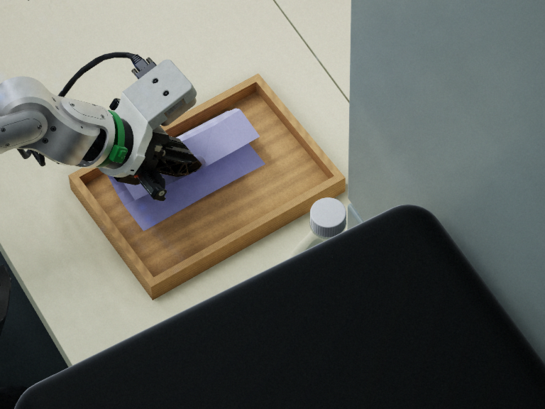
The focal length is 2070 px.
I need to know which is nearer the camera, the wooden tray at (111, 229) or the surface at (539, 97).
The surface at (539, 97)
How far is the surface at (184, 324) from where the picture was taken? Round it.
1.6 m
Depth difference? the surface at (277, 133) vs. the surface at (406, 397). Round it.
0.6 m
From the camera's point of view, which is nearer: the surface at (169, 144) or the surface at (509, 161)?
The surface at (509, 161)
